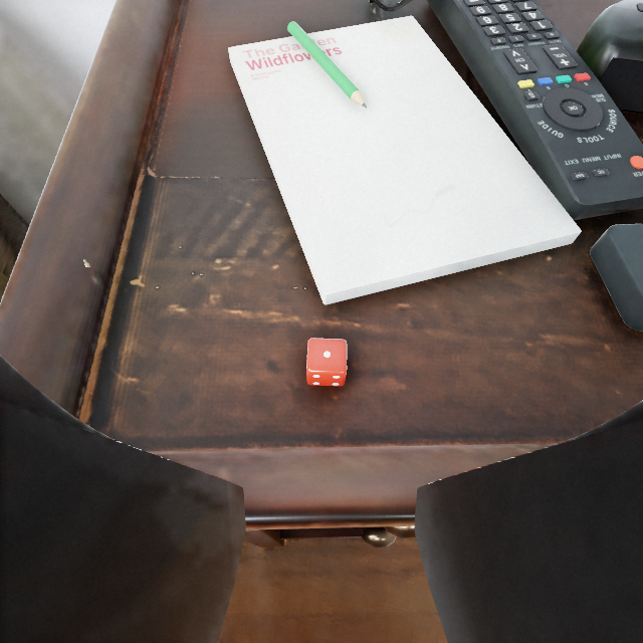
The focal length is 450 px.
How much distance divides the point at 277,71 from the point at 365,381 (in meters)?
0.192

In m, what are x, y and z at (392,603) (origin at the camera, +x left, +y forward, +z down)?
(-0.113, 0.710, 0.448)

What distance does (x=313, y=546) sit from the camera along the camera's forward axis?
0.748 metres

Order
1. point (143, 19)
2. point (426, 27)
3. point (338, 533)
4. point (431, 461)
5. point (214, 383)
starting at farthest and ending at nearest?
point (338, 533), point (426, 27), point (143, 19), point (214, 383), point (431, 461)

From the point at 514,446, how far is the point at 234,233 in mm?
149

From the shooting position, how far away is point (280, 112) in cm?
24.2

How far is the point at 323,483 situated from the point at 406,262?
10.2cm

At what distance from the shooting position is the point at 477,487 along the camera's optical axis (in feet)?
0.205

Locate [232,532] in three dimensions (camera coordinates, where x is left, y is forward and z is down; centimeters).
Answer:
(1.7, 8.6, 4.1)

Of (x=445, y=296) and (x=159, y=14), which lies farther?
(x=159, y=14)

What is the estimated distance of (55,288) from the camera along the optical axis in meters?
0.171

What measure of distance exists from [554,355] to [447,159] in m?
0.110

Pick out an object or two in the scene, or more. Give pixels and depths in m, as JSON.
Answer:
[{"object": "white notepad", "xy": [443, 162], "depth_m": 0.225}, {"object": "green writing utensil", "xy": [314, 52], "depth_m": 0.260}]

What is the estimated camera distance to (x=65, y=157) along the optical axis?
19.8 cm

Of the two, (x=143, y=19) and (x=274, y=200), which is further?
(x=143, y=19)

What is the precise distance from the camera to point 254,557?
0.738 metres

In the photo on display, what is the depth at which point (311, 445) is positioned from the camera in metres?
0.165

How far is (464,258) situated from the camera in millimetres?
196
